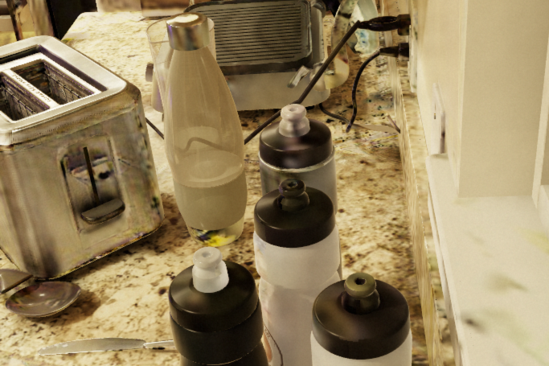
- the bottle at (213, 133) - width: 90 mm
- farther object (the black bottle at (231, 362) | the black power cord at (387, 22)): the black power cord
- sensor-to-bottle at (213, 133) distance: 896 mm
